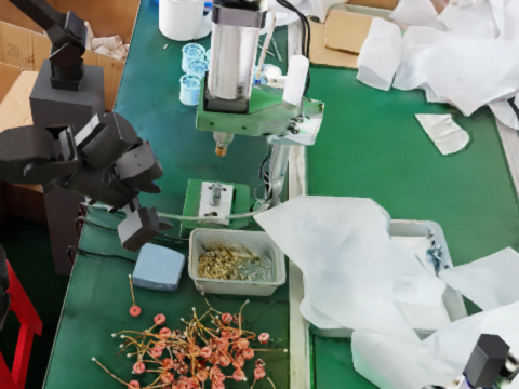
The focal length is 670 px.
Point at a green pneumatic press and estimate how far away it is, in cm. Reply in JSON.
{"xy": [237, 57], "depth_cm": 99.9}
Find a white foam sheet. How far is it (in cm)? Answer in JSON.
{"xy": [349, 251], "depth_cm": 122.5}
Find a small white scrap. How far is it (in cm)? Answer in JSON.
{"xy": [455, 136], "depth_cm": 161.5}
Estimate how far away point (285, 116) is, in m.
1.095
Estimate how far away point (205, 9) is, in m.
1.792
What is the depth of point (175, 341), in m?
1.143
